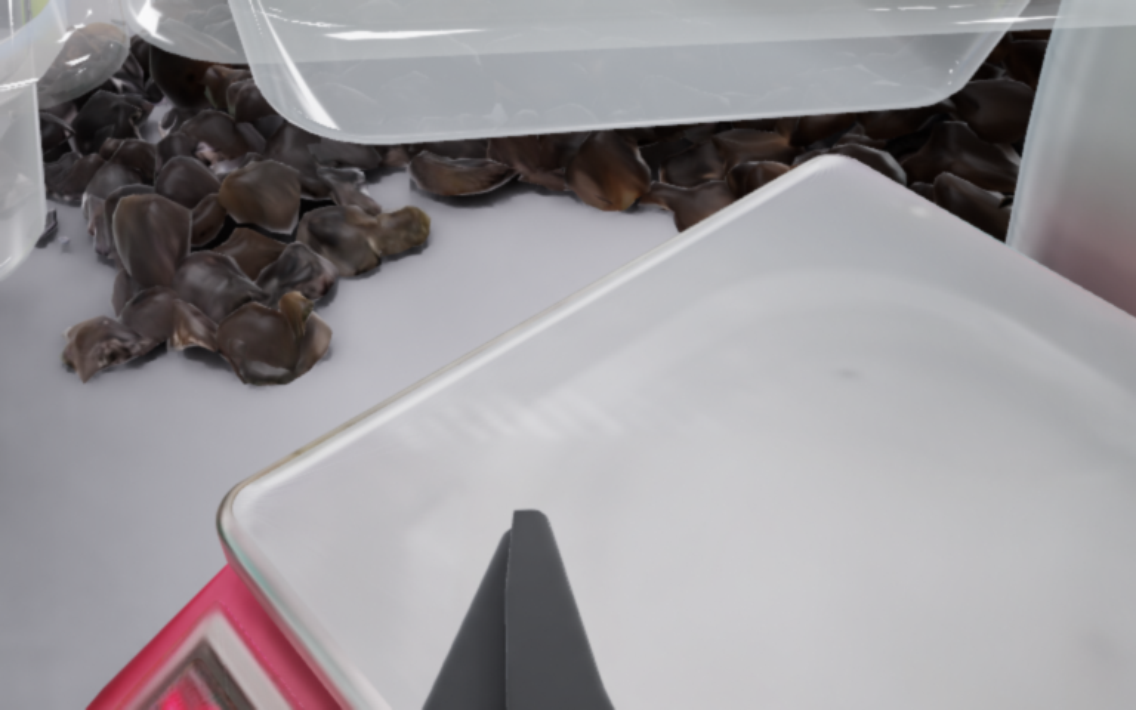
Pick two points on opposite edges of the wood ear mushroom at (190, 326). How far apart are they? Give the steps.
Physical size ≈ 1.7 cm
Opposite edges: (173, 326), (217, 326)
Size in the image = 217 - 173 = 44 px
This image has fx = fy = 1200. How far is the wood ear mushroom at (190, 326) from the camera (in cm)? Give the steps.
Distance from the camera = focal length * physical size / size in the image = 1200 * 1.7 / 44 = 46.4 cm
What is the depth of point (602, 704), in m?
0.092
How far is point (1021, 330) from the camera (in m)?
0.320
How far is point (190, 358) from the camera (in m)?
0.460
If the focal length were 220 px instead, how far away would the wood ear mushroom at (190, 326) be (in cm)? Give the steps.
Distance from the camera = focal length * physical size / size in the image = 220 * 1.7 / 44 = 8.5 cm
